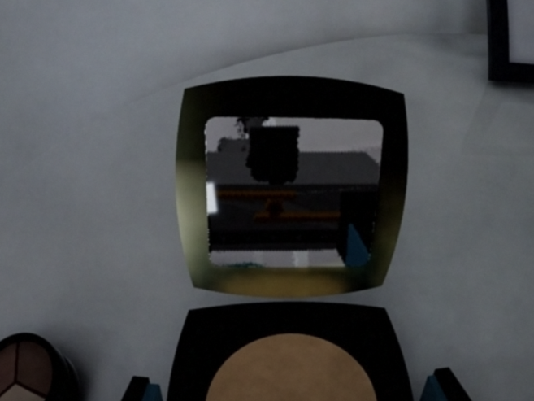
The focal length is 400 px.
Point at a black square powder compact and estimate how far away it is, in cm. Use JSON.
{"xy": [280, 176], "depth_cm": 10.7}
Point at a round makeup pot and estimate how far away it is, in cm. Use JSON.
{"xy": [15, 389], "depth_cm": 13.0}
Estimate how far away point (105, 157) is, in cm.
28.8
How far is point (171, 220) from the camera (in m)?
0.224
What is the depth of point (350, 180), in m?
0.107
